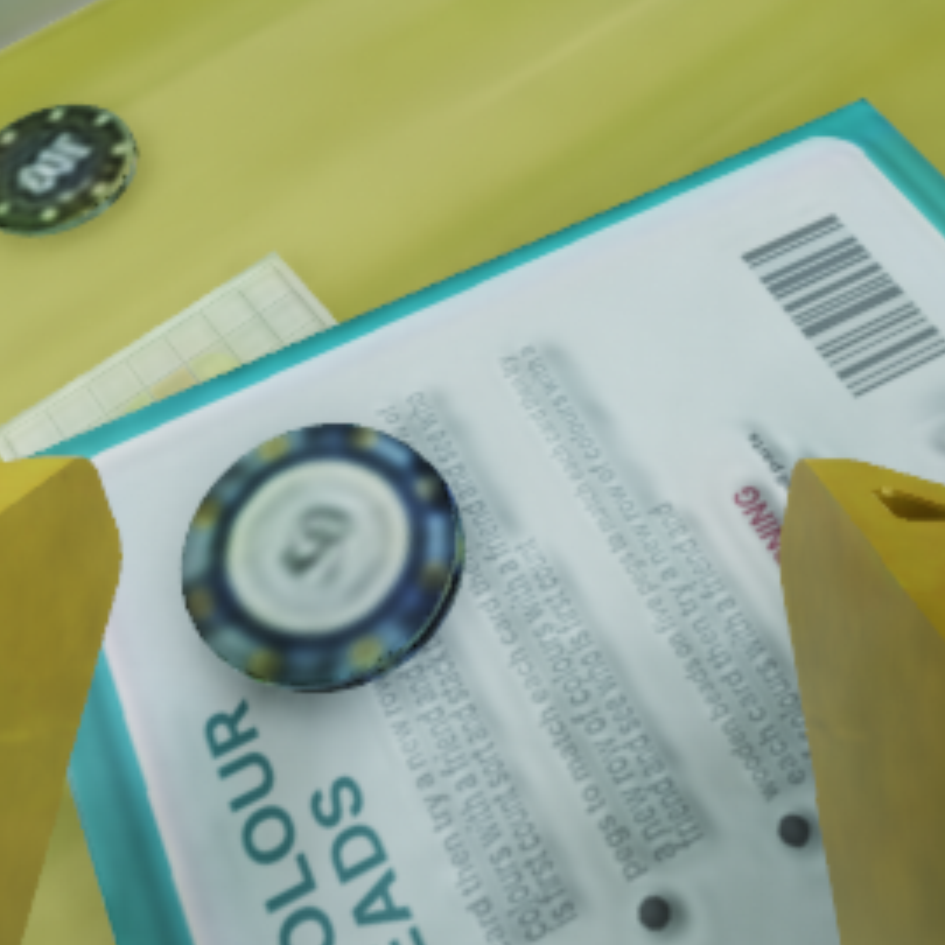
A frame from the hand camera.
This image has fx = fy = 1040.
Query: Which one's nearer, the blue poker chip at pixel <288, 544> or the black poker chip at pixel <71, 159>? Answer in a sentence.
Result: In the depth comparison of the blue poker chip at pixel <288, 544> and the black poker chip at pixel <71, 159>, the closer one is the blue poker chip.
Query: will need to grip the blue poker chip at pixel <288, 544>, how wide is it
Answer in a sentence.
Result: The blue poker chip at pixel <288, 544> has a width of 4.0 cm.
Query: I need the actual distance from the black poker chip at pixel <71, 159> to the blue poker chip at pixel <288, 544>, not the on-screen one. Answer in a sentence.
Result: The blue poker chip at pixel <288, 544> lies at a distance from the black poker chip at pixel <71, 159> of about 14.5 cm.
